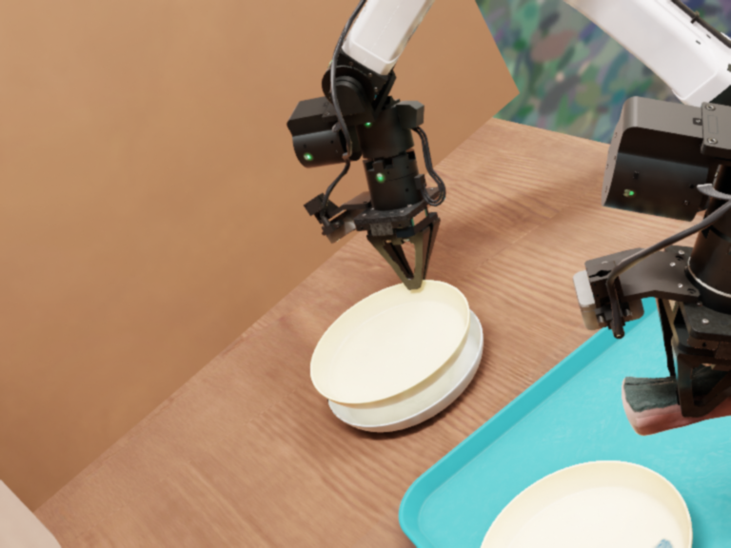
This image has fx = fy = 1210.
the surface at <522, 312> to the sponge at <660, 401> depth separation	0.43 m
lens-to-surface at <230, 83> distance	1.45 m
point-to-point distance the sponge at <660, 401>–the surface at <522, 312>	0.43 m
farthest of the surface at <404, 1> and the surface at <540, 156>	The surface at <540, 156>
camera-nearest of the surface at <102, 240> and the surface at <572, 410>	The surface at <572, 410>
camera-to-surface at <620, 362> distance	1.16 m
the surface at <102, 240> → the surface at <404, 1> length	0.48 m
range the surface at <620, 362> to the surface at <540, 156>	0.43 m
